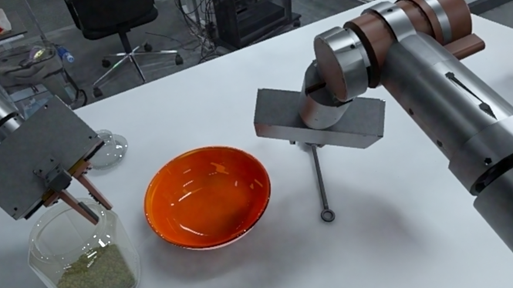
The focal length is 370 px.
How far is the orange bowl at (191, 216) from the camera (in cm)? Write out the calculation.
Physical span ≈ 20.0 cm
Edges: (144, 197), (269, 197)
Apparent span = 269 − 144 = 125 px
Depth = focal length × physical span ÷ apparent span = 370 × 20.0 ÷ 125 = 59.2 cm
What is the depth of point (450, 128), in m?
0.215
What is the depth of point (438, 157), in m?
0.632
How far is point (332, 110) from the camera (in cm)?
32.6
